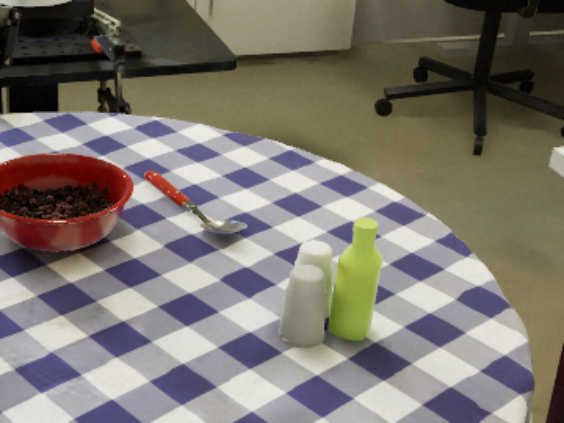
the spoon at (221, 229) depth value: 1.112 m.
the surface at (403, 265) rearward offset from the green bottle at (361, 259): 0.171 m.
the red bowl at (90, 229) camera depth: 1.059 m.
viewer distance to the grey shaker at (295, 318): 0.960 m.
the surface at (86, 357) depth: 0.929 m.
viewer distance to the surface at (16, 242): 1.070 m.
